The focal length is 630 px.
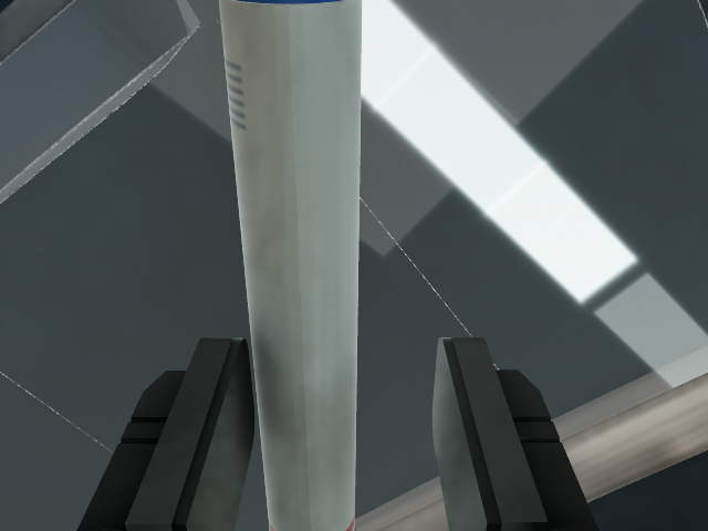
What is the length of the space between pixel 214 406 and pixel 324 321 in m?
0.021

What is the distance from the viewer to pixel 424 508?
145 millimetres

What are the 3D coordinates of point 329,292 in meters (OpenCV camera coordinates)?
(-0.004, 0.004, 0.093)

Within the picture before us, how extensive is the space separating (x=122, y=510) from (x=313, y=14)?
0.062 metres

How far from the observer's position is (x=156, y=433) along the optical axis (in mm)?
85

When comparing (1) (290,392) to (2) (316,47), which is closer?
(2) (316,47)

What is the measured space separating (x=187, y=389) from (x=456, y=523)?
4.1 centimetres

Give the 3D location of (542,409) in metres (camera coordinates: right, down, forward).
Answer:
(0.027, 0.020, 0.089)

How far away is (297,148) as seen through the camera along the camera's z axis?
0.080 meters

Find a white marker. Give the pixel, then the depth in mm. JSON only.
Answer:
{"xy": [293, 330], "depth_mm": 95}

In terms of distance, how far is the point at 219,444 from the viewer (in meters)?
0.082

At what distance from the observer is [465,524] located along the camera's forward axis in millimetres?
80

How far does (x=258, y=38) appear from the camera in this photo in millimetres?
73

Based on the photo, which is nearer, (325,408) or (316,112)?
(316,112)

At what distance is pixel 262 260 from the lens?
9.0 cm

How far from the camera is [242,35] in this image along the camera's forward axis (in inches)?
2.93
